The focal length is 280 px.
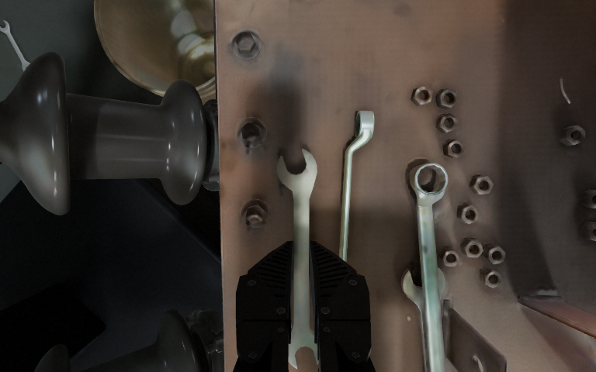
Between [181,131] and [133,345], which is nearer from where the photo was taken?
[181,131]

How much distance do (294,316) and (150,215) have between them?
1.690 ft

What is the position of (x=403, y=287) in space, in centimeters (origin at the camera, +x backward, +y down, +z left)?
(-23.9, 8.7, -9.0)

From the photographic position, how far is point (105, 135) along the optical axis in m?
0.228

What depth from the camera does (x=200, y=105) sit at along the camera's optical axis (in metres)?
0.255

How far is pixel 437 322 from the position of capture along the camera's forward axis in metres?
0.233

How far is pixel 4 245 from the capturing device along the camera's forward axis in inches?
24.31

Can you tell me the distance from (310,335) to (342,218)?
89 mm

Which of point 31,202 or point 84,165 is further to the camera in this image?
point 31,202

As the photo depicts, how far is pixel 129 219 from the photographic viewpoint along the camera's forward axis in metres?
0.611

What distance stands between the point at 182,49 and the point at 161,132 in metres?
0.765

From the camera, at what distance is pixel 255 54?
0.757 ft

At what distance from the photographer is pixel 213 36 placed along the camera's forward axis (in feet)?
2.908

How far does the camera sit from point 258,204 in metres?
0.239

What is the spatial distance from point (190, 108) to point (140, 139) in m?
0.051

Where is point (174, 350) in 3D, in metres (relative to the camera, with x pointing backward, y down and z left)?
(-0.274, 0.161, 0.121)

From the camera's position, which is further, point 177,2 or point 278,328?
point 177,2

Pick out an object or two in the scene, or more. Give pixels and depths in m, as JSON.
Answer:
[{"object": "small brown bracket plate", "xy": [461, 358], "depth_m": 0.224}, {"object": "hex nut", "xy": [415, 99], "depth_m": 0.226}, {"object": "silver double ring wrench", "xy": [437, 365], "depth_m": 0.233}, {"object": "silver open end wrench", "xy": [300, 293], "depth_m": 0.204}]
